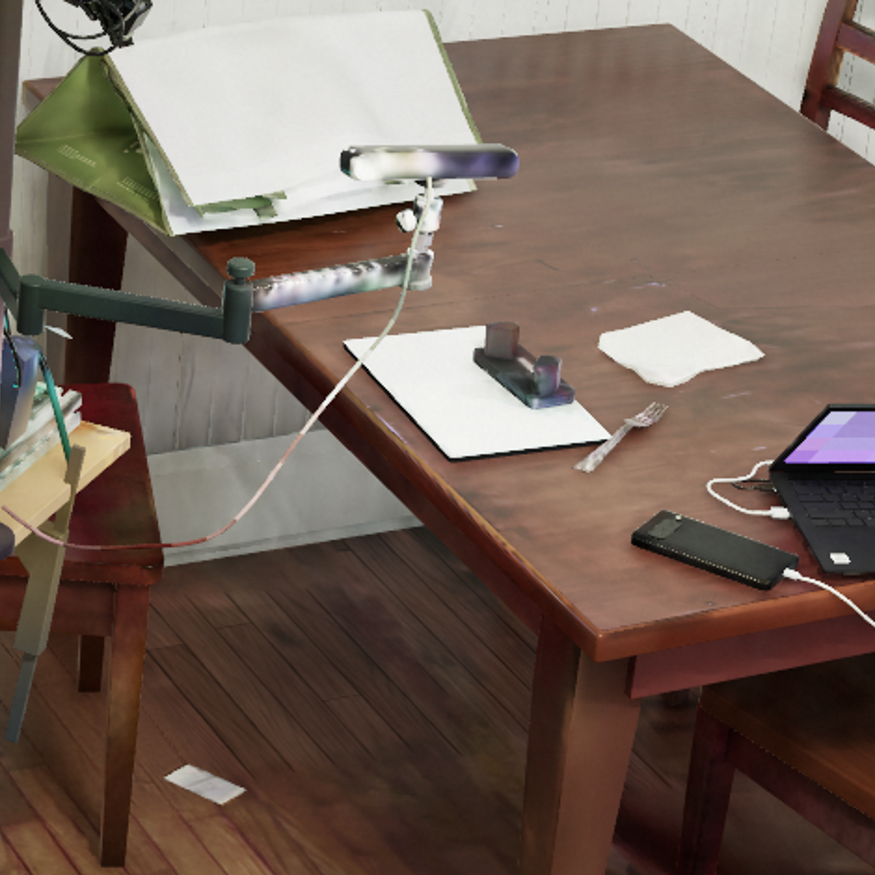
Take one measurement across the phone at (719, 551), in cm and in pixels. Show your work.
Real span ≈ 16.5 cm
Opposite edges: (643, 525), (783, 574)
Span in the image = √((783 - 643)² + (574 - 525)²) = 148 px
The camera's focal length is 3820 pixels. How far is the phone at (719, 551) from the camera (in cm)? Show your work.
Depth = focal length · real span / span in the image = 3820 · 16.5 / 148 = 425.9 cm
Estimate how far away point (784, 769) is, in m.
4.39
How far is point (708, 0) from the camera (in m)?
5.52
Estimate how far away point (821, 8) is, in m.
5.63
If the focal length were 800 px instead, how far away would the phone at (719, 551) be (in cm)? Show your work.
Depth = focal length · real span / span in the image = 800 · 16.5 / 148 = 89.2 cm
